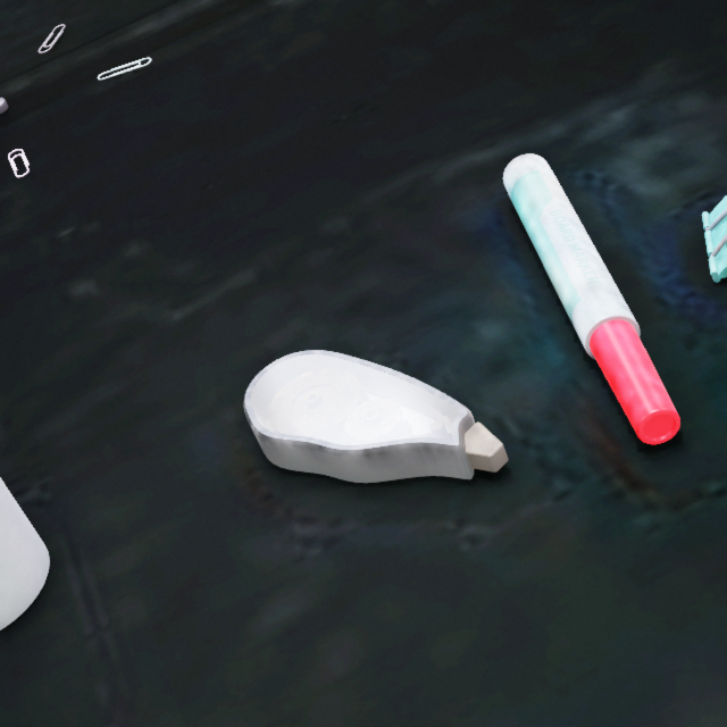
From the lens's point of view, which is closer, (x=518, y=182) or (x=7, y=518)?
(x=7, y=518)

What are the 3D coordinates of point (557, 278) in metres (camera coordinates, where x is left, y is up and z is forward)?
(-0.060, 0.026, 0.461)

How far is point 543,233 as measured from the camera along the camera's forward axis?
18.80 inches

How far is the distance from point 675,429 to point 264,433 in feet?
0.404

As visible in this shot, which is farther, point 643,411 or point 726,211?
point 726,211

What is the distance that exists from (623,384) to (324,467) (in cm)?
9.2

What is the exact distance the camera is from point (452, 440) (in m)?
0.419

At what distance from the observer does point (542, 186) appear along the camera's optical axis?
0.495 metres

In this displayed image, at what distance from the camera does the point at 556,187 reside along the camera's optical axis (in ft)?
1.626

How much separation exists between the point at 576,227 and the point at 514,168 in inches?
1.81

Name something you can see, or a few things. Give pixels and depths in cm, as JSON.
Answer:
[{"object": "marker", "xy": [585, 283], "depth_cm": 44.9}]

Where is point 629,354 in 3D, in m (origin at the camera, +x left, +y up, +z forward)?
(-0.076, 0.002, 0.421)

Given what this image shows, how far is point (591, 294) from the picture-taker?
44.4cm

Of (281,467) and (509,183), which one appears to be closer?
(281,467)

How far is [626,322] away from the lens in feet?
1.426

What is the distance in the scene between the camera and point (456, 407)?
1.408 feet

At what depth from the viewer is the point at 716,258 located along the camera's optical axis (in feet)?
1.511

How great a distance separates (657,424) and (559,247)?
0.084 m
